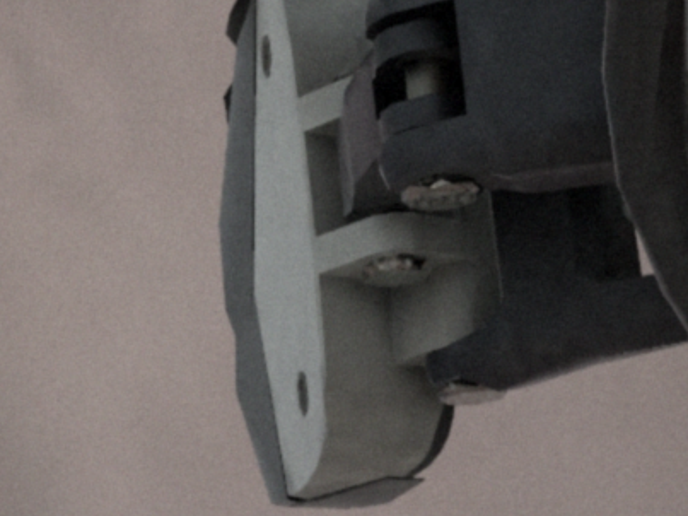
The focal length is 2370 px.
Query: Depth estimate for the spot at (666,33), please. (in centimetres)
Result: 17.7
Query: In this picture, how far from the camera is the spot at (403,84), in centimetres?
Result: 23.7
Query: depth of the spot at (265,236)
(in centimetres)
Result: 28.1
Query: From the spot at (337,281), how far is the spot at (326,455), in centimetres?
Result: 1.9
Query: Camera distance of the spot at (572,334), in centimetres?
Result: 23.9
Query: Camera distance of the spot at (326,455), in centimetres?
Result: 25.7
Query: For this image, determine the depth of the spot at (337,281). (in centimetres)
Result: 25.5
